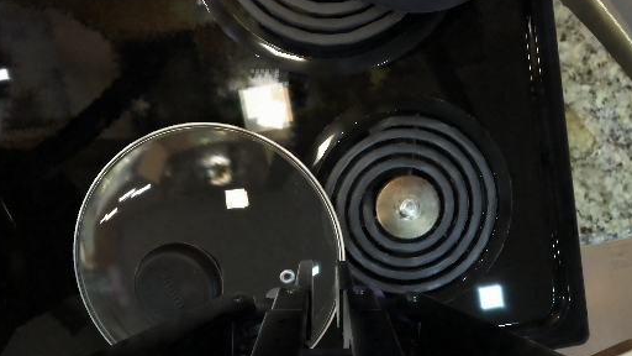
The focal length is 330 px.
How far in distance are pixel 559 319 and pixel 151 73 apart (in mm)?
409

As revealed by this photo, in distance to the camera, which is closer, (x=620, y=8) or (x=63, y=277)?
(x=620, y=8)

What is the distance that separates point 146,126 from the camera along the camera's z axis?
0.906 feet

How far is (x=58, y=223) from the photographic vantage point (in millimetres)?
281

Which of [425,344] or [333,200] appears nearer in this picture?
[425,344]

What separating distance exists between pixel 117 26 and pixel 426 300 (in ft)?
1.000

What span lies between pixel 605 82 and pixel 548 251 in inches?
7.47

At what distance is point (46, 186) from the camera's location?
279 mm

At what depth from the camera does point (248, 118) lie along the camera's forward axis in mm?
275

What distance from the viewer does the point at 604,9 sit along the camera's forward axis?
16.2cm

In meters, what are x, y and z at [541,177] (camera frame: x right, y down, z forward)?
(0.195, 0.000, 0.277)

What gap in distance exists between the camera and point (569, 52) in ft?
1.065

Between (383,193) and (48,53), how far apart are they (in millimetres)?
297

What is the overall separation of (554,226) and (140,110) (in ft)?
1.201

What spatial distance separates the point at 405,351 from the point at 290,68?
0.740 ft

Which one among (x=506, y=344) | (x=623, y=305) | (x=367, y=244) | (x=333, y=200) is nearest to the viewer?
(x=506, y=344)

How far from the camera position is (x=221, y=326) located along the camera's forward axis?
10.4 centimetres

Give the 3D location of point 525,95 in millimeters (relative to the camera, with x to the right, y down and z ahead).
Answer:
(177, -69, 273)

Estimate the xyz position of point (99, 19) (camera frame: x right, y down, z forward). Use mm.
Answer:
(-176, -129, 271)

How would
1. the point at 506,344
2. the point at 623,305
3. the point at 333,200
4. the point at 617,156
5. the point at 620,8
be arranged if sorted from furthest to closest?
the point at 623,305 > the point at 617,156 > the point at 333,200 > the point at 620,8 > the point at 506,344

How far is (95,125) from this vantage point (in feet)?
0.906

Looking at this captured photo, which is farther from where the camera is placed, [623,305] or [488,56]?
[623,305]

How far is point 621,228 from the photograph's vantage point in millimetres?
334
